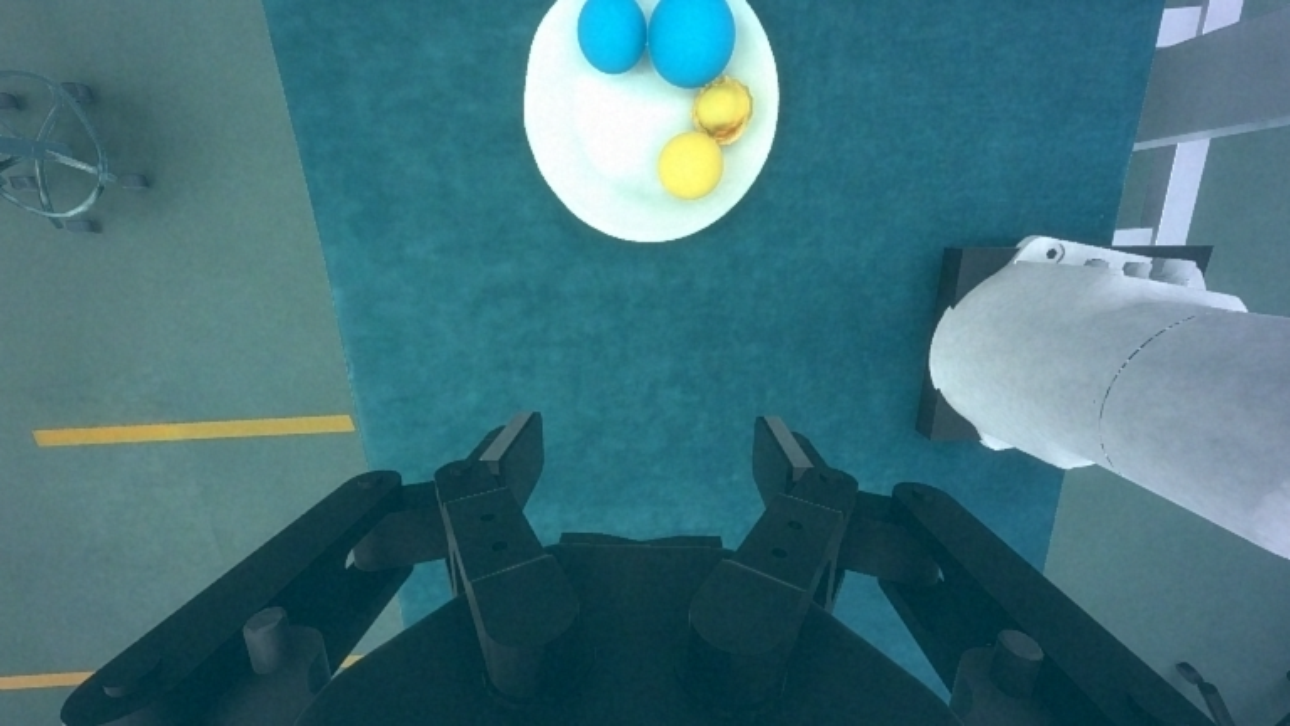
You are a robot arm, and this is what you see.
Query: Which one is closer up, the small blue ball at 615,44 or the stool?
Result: the small blue ball
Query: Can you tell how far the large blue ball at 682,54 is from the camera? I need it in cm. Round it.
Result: 31 cm
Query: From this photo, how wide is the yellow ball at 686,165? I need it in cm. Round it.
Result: 5 cm
